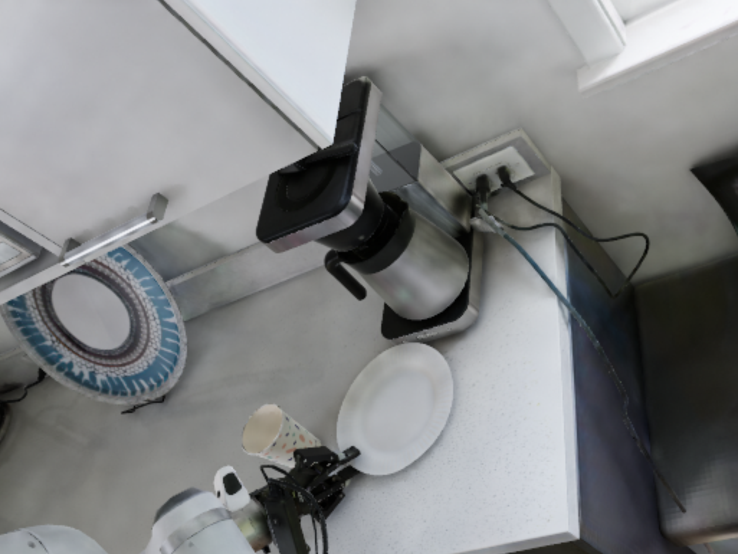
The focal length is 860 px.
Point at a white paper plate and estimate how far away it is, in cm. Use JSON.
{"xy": [420, 394], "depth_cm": 137.8}
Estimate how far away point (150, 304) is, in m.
1.666
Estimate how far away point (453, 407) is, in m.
1.330
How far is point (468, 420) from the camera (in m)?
1.301
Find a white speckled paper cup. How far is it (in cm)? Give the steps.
Position in the image: (265, 442)
Edge pixels: (262, 457), (294, 420)
Span in pixels = √((294 - 262)² + (457 - 420)²) = 49 px
True span ≈ 7.6 cm
Distance from the camera = focal length × true span / span in pixels = 860 × 7.6 / 49 = 133.4 cm
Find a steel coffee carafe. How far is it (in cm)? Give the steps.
Position in the image: (423, 291)
Edge pixels: (375, 293), (435, 224)
Span in pixels = √((435 - 375)² + (293 - 224)²) = 91 px
True span ≈ 14.4 cm
Distance from the camera = focal length × true span / span in pixels = 860 × 14.4 / 91 = 136.1 cm
